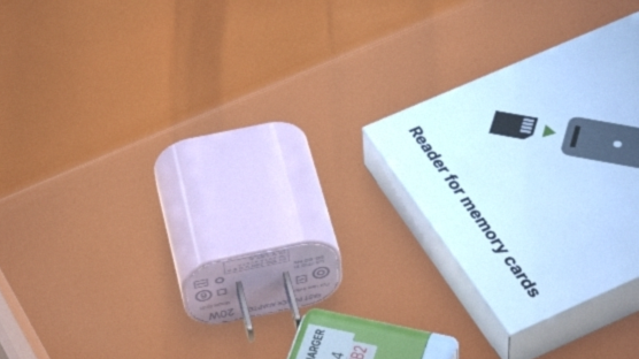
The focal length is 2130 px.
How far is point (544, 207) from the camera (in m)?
0.570
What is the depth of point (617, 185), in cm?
57.3
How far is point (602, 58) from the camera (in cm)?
60.3
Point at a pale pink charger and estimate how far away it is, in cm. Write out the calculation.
Position in the image: (261, 188)
Endpoints: (227, 131), (269, 313)
Size in the image = sqrt((269 - 227)^2 + (313 - 131)^2) = 187 px
Real size: about 5.1 cm
Distance = focal length * real size / size in the image = 2130 * 5.1 / 187 = 58.1 cm
